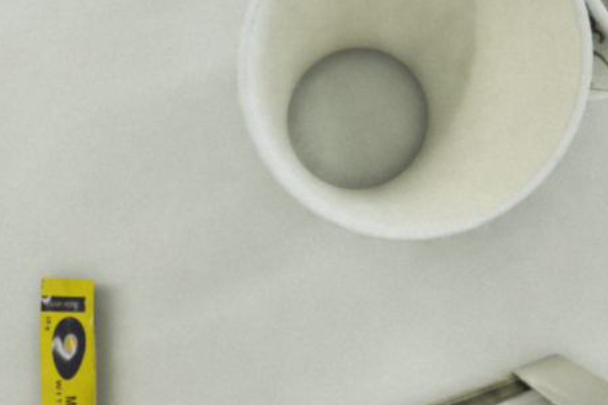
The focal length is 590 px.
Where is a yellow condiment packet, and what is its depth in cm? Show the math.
Position in the image: (76, 341)
Edge pixels: (41, 393), (96, 393)
Size in pixels = 96 - 41 = 55 px
Real size: about 2.6 cm
Depth = focal length * real size / size in pixels = 590 * 2.6 / 55 = 27.9 cm
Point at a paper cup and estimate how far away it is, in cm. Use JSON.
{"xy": [444, 104], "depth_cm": 23.2}
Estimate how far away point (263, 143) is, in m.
0.151
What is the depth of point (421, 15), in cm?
20.6
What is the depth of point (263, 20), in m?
0.158
